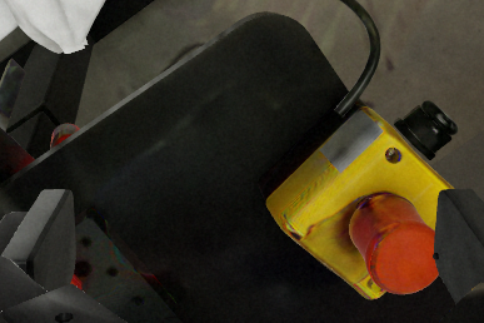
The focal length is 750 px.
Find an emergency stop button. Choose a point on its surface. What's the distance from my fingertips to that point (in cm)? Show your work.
Where the fingertips would meet: at (251, 196), depth ≈ 18.5 cm
Emergency stop button: at (338, 189), depth ≈ 38.3 cm
Forward = object depth - fingertip depth = 38.3 - 18.5 = 19.8 cm
Right of the fingertips ≈ 5.4 cm
Down from the fingertips ≈ 2.9 cm
Total distance = sqrt(forward^2 + right^2 + down^2) = sqrt(19.8^2 + 5.4^2 + 2.9^2) = 20.7 cm
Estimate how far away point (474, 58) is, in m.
1.338
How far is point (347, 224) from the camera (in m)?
0.387
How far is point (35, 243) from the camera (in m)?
0.140
